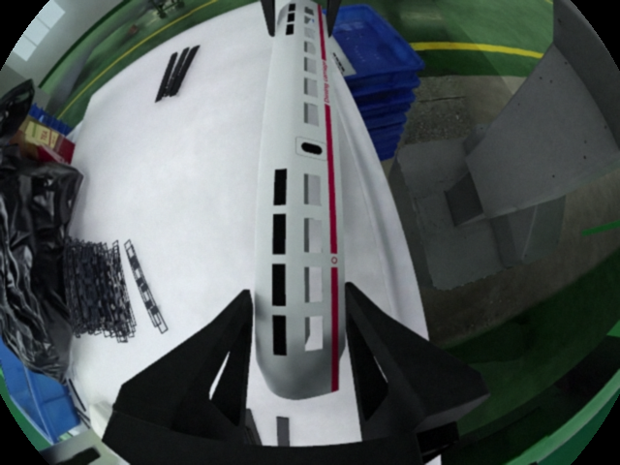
Which way is the black window strip at pixel (153, 309), left or right of the gripper jaws? Tell me briefly.
=> From what I can see, left.
Which way, up or down in the wrist camera picture, should the jaws move so they point straight at the black window strip at pixel (153, 309)? Tell me briefly.
=> Needs to go down.
Is the black window strip at pixel (153, 309) beyond where the jaws end up after a 3 inches advance along their pointing direction? Reply YES or NO.
=> NO.
